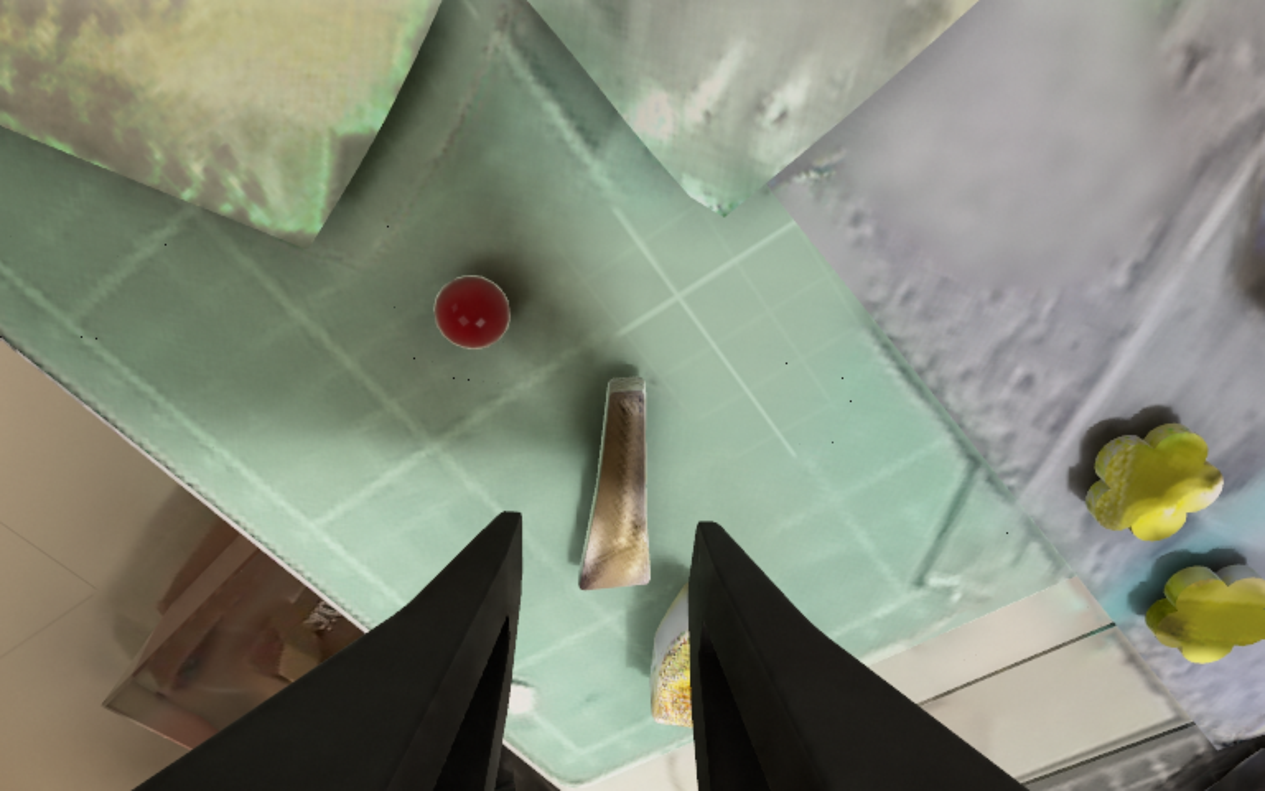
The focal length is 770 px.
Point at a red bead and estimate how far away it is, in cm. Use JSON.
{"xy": [463, 299], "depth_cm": 10.6}
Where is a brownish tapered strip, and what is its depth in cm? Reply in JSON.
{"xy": [611, 564], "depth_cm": 13.6}
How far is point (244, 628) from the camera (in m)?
1.017
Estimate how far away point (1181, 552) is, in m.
0.139
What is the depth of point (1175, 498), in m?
0.125
